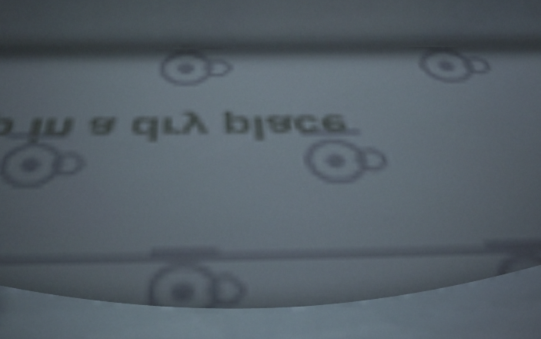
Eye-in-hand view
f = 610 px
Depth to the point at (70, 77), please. roughly 8.7 centimetres
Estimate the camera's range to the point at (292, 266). roughly 6.8 centimetres
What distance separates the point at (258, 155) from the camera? roughly 7.8 centimetres
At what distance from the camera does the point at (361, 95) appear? roughly 8.6 centimetres
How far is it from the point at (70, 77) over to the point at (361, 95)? roughly 4.1 centimetres
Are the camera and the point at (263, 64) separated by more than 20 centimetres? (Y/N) N
